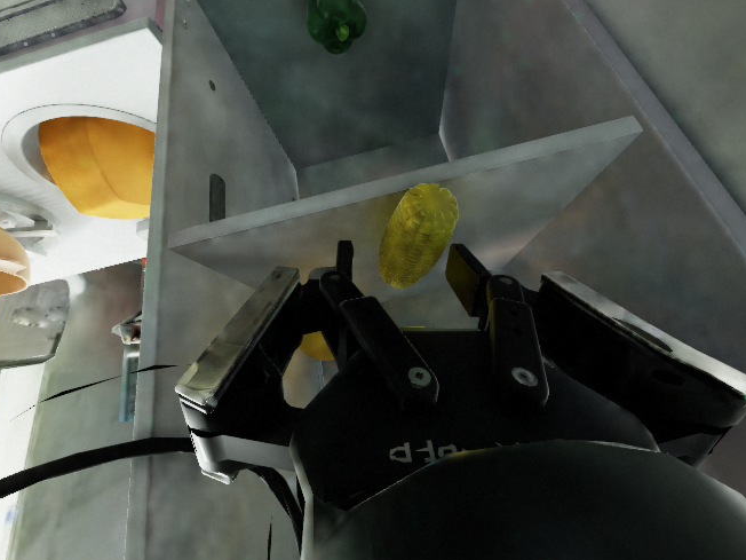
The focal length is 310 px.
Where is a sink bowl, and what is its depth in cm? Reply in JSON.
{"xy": [24, 134], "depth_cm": 25.8}
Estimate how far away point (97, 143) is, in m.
0.268
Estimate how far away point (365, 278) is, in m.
0.285
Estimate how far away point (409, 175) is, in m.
0.151
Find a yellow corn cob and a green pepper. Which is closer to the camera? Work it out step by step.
Yellow corn cob: pixel (407, 262), depth ~ 15.2 cm
Green pepper: pixel (334, 28), depth ~ 25.4 cm
Comparison: 15.2 < 25.4
Closer: yellow corn cob
